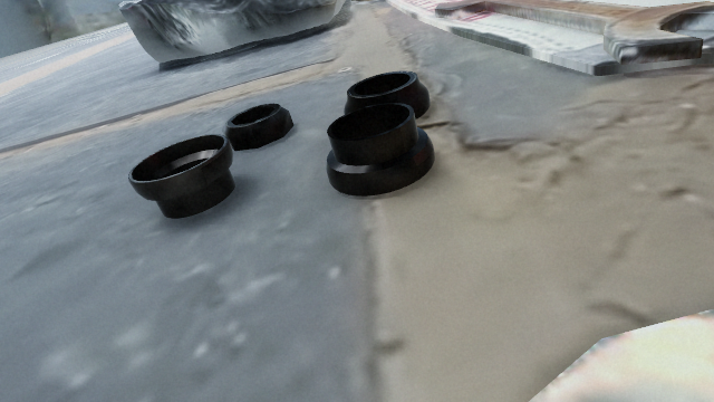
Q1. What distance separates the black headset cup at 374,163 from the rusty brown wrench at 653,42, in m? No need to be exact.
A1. The distance is about 0.12 m.

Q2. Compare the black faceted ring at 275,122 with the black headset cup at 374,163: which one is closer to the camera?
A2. The black headset cup is the nearer one.

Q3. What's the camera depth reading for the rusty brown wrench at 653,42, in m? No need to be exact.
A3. It's 0.16 m away.

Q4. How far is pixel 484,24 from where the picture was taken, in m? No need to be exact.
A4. Close to 0.28 m.

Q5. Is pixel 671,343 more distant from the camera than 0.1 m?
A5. No

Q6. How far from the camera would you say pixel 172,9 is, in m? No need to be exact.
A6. About 0.42 m from the camera.

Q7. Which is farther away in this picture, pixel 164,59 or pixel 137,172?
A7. Farther: pixel 164,59

